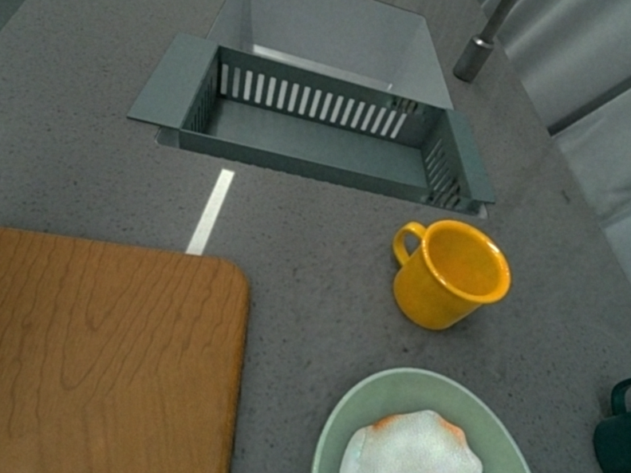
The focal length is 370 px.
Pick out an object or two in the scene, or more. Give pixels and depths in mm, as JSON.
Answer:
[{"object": "gray-green slotted basket", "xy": [171, 100], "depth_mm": 421}, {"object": "yellow mug", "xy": [443, 262], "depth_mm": 360}]

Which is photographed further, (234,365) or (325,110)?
(325,110)

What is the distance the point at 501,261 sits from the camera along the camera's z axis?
1.020 feet

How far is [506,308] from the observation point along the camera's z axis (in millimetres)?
374

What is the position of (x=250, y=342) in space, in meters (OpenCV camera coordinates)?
(-0.051, 0.083, 0.285)

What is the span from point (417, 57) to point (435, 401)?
30.09 inches

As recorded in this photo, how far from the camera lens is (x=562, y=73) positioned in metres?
0.649

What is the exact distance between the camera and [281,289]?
1.049ft

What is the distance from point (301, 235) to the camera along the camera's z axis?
360 millimetres

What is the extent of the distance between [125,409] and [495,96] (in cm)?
72.0

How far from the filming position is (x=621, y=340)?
0.388m

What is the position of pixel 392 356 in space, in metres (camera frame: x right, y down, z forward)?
(0.066, 0.101, 0.310)

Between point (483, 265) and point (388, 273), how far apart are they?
0.085 meters

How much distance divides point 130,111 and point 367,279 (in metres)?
0.308

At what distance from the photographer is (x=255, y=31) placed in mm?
859

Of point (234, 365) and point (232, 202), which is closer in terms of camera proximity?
point (234, 365)

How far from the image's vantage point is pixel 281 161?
428 mm
